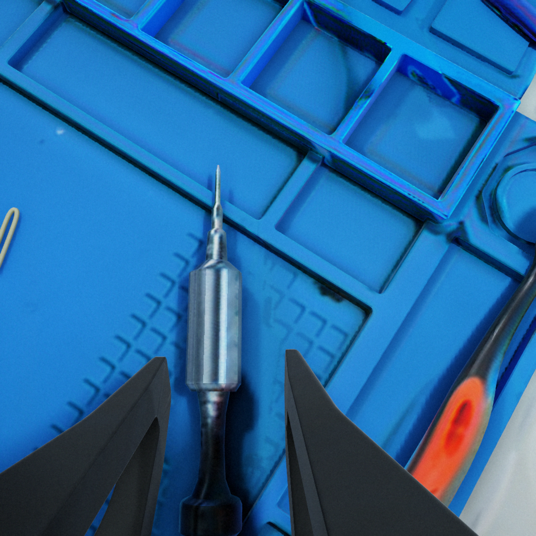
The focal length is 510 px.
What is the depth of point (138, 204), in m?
0.167
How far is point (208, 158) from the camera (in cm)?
17.1
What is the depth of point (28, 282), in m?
0.161
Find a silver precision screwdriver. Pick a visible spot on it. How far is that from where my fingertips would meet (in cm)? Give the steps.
Where the fingertips would meet: at (226, 373), depth: about 12.8 cm
Silver precision screwdriver: at (205, 353), depth: about 14.0 cm
Forward = object depth - fingertip depth = 14.0 - 12.8 = 1.2 cm
Right of the fingertips: about -0.7 cm
Down from the fingertips: about -0.3 cm
Straight-line distance = sqrt(forward^2 + right^2 + down^2) = sqrt(1.2^2 + (-0.7)^2 + (-0.3)^2) = 1.4 cm
